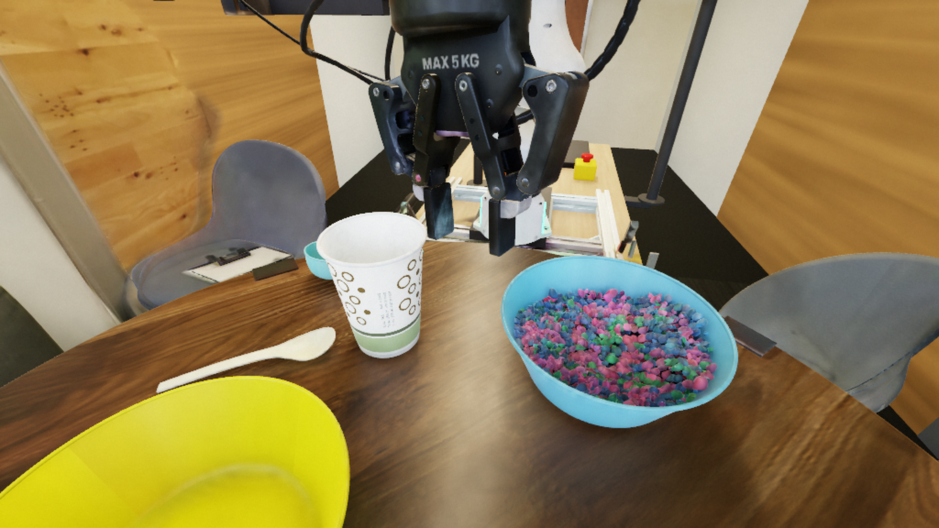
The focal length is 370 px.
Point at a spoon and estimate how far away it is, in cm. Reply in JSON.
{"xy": [317, 345], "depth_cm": 35.5}
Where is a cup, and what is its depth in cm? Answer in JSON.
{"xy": [375, 277], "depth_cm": 28.2}
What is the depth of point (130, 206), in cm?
153.3
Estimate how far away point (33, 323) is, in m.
1.031
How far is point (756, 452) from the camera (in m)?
0.273
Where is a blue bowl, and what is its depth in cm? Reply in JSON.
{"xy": [535, 289], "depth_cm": 35.8}
